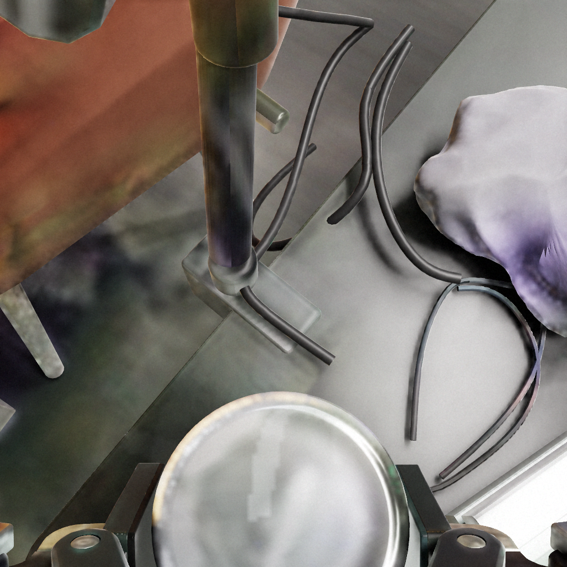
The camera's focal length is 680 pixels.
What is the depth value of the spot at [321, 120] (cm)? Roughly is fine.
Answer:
118 cm
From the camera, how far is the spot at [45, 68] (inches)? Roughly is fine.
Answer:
16 in
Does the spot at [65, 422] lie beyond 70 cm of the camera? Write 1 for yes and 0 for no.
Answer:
1
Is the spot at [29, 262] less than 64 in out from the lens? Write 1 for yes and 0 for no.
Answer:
1
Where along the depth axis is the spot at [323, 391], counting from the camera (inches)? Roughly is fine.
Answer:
11 in
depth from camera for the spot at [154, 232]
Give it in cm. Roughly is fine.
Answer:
111 cm
